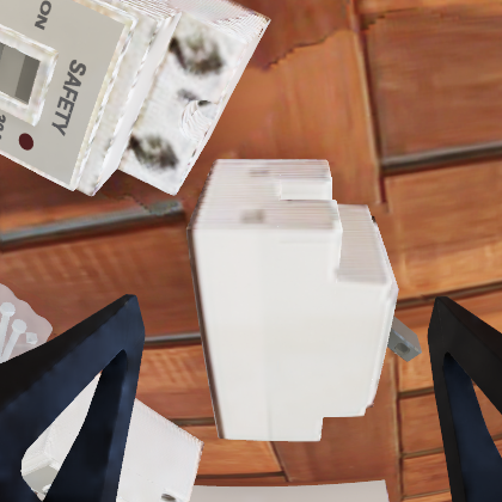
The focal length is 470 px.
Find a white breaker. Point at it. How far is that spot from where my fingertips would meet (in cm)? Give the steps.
Where the fingertips would meet: at (285, 317), depth ~ 11.7 cm
White breaker: at (263, 346), depth ~ 11.5 cm
Forward = object depth - fingertip depth = 11.5 - 11.7 = -0.2 cm
Right of the fingertips ~ -0.6 cm
Down from the fingertips ~ 0.7 cm
Total distance = sqrt(forward**2 + right**2 + down**2) = sqrt((-0.2)**2 + (-0.6)**2 + 0.7**2) = 0.9 cm
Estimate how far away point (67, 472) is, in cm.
8.6
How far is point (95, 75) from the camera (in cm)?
7.0
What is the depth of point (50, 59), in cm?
6.6
